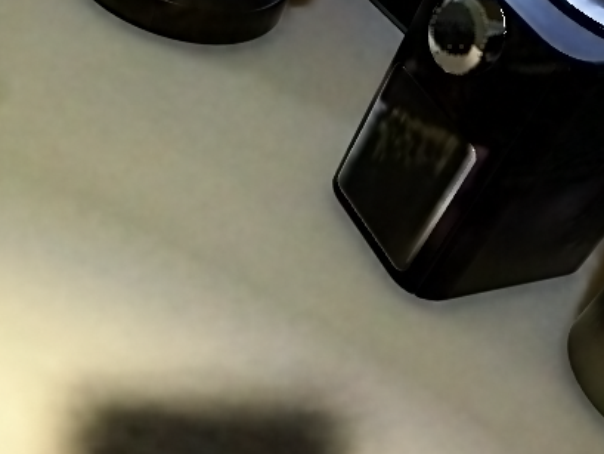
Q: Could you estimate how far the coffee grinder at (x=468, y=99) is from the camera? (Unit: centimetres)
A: roughly 49.2 cm
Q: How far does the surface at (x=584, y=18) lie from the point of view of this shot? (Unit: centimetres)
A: roughly 48.2 cm
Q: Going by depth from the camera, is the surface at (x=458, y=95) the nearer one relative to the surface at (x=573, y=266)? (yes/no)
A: yes
